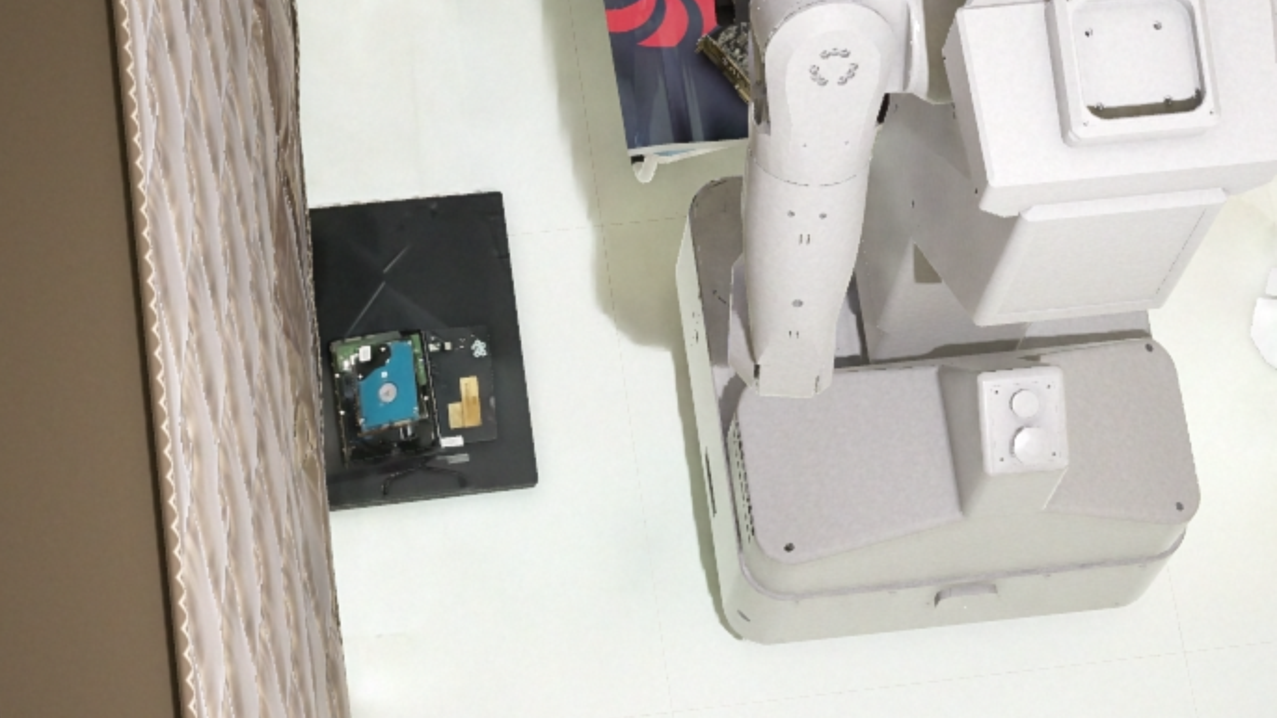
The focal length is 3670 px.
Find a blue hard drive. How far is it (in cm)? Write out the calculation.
Position in the image: (395, 393)
Endpoints: (380, 344), (389, 442)
Span in the image = √((389 − 380)² + (442 − 344)²) = 98 px
Actual span ≈ 11.9 cm
Depth = focal length × actual span ÷ span in the image = 3670 × 11.9 ÷ 98 = 445.6 cm
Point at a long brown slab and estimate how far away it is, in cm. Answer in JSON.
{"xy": [129, 183], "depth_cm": 303.5}
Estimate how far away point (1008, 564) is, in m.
3.976
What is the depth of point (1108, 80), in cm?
310.1
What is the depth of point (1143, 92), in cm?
310.1
